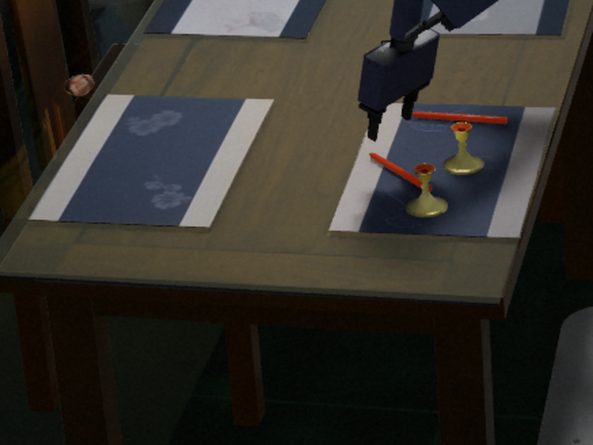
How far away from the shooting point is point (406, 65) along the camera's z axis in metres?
4.38

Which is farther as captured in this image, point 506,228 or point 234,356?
point 234,356

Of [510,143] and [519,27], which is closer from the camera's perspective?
[510,143]

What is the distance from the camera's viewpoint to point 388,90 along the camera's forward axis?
4370 millimetres

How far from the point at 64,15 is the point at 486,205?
1.36m

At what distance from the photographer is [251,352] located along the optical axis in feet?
17.03

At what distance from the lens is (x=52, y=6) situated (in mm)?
5338

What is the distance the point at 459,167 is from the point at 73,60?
1244 mm

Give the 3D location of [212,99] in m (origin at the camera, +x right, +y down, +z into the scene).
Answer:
(-0.146, -0.213, 4.814)

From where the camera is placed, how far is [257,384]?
17.181 ft

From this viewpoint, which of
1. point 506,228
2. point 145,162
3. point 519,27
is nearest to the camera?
point 506,228

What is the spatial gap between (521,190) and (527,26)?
0.62m

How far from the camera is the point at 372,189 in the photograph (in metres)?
4.49

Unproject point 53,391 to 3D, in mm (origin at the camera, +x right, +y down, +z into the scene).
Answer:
(-468, 325, 5359)

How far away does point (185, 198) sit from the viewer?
14.772 ft

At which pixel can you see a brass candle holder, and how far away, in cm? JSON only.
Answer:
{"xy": [424, 174], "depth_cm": 436.9}

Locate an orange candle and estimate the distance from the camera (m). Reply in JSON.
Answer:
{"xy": [474, 117], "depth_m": 4.659}

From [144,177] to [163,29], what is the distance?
0.58 meters

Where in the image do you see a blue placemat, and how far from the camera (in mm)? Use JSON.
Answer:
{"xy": [156, 144], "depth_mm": 4680}

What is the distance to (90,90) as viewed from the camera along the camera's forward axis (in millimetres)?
5202
